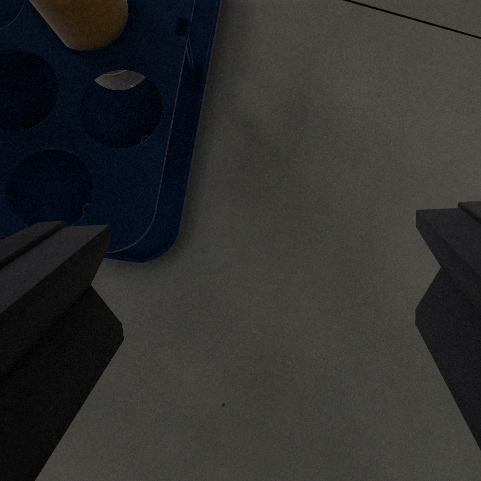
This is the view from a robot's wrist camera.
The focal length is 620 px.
| gap fingertips the surface at (12,203) | 17.8 centimeters |
| end effector tip to the surface at (220,164) distance | 15.4 centimeters |
| Camera frame vertical offset sign from the gripper axis for the surface at (391,448) | down |
| end effector lateral offset to the surface at (391,448) | right by 4.4 centimeters |
